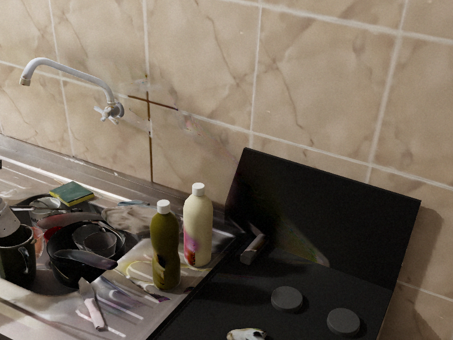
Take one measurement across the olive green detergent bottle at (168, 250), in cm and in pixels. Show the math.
True span ≈ 6.1 cm
Opposite edges: (153, 251), (178, 250)
Span in pixels = √((178 − 153)² + (251 − 250)²) = 25 px
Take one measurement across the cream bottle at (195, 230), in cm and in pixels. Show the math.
True span ≈ 7.6 cm
Opposite edges: (183, 230), (212, 230)
Span in pixels = 212 − 183 = 29 px
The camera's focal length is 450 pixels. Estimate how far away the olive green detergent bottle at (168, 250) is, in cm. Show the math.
Depth = focal length × true span ÷ span in pixels = 450 × 6.1 ÷ 25 = 109.8 cm
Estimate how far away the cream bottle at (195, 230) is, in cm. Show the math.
Depth = focal length × true span ÷ span in pixels = 450 × 7.6 ÷ 29 = 117.9 cm
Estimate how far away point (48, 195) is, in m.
1.51
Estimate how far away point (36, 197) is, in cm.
149.7
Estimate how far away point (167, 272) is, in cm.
115.2
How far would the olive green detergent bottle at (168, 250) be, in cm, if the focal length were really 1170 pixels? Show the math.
Depth = focal length × true span ÷ span in pixels = 1170 × 6.1 ÷ 25 = 285.5 cm
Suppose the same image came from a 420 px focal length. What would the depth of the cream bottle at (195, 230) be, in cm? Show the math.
Depth = focal length × true span ÷ span in pixels = 420 × 7.6 ÷ 29 = 110.1 cm
